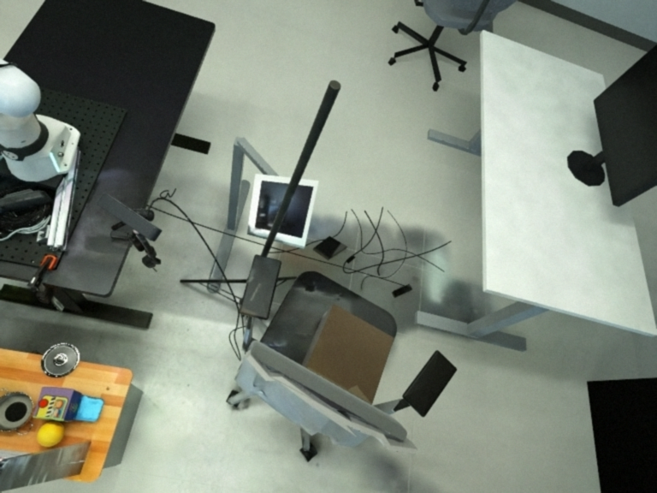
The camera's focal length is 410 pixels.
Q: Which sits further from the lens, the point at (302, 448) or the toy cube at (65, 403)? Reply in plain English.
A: That's the point at (302, 448).
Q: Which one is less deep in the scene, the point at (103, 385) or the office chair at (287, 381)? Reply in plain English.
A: The office chair at (287, 381) is nearer the lens.
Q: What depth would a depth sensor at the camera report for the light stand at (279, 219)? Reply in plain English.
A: It's 111.7 centimeters away.
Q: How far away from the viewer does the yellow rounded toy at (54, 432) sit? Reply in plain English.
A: Estimated at 108.0 centimeters.
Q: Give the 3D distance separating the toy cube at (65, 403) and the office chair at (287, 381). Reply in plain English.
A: approx 61.2 centimeters
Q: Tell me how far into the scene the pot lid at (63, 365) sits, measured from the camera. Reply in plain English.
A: It's 119.4 centimeters away.
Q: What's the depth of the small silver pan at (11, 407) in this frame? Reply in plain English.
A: Roughly 112.4 centimeters from the viewpoint.
